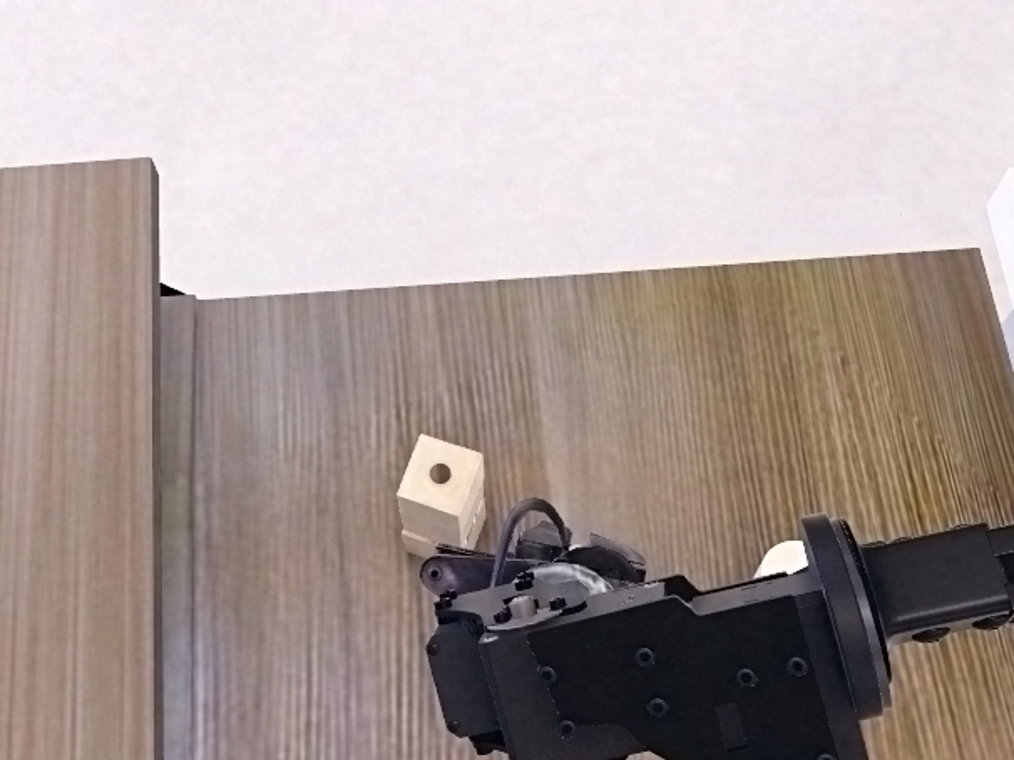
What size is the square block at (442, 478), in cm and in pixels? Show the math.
Real size ≈ 3.8 cm
Endpoints: (427, 523), (454, 445)
Apparent size = √((454 - 427)² + (523 - 445)²) = 83 px
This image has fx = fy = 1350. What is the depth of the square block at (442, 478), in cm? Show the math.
Distance = focal length × real size / apparent size = 1350 × 3.8 / 83 = 61.8 cm
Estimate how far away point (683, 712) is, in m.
0.32
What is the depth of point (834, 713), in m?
0.32
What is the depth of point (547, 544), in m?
0.47
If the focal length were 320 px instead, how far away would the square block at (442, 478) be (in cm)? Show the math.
Distance = focal length × real size / apparent size = 320 × 3.8 / 83 = 14.7 cm
